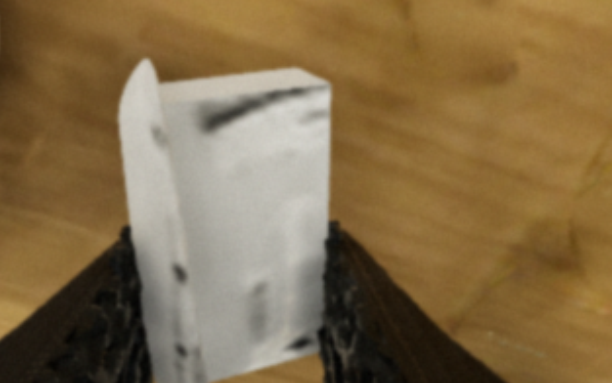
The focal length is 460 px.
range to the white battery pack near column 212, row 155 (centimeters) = 6.2
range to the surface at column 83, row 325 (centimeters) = 5.0
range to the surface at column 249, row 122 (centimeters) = 6.2
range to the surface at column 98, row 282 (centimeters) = 5.9
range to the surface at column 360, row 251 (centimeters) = 7.2
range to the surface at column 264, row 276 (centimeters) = 7.4
